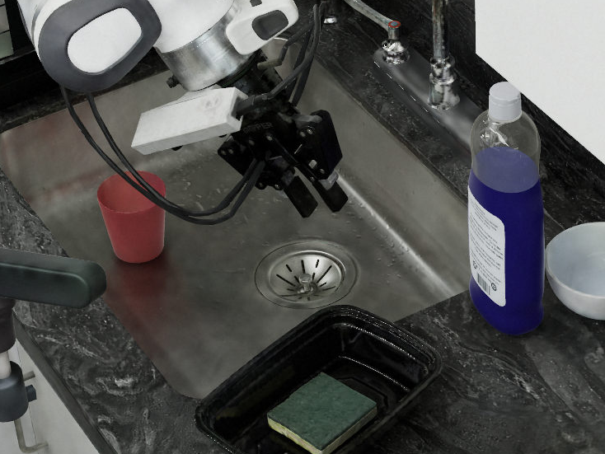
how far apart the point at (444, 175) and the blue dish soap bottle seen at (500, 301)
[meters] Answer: My estimate is 0.3 m.
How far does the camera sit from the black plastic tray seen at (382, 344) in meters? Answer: That's 2.1 m.
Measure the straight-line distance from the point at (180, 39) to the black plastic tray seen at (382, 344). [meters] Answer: Estimated: 0.4 m.
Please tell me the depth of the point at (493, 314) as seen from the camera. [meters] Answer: Maybe 2.2 m.
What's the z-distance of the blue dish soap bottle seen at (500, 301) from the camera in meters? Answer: About 2.2 m from the camera.
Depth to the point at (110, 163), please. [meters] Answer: Estimated at 2.2 m.
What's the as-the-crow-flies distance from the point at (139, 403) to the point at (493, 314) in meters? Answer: It comes to 0.4 m.
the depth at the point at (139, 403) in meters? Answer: 2.1 m from the camera.
